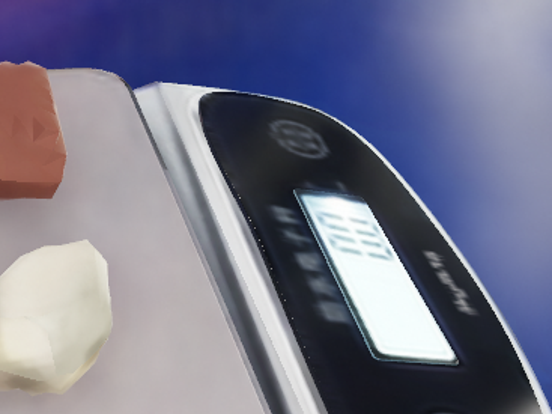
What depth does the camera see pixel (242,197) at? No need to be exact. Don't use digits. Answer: Twenty-four centimetres.
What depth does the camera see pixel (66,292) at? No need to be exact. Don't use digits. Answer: Seventeen centimetres.
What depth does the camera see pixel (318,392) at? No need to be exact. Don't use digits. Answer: Twenty centimetres.
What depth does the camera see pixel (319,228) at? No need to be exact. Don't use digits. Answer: Twenty-four centimetres.
